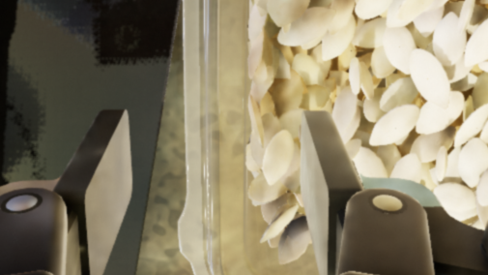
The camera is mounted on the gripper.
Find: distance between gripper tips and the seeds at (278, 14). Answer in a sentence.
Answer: That's about 45 millimetres.
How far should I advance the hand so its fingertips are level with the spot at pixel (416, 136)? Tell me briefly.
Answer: The spot at pixel (416, 136): 58 millimetres.
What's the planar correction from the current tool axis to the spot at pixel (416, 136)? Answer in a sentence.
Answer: It's 67 millimetres to the right and 25 millimetres down.
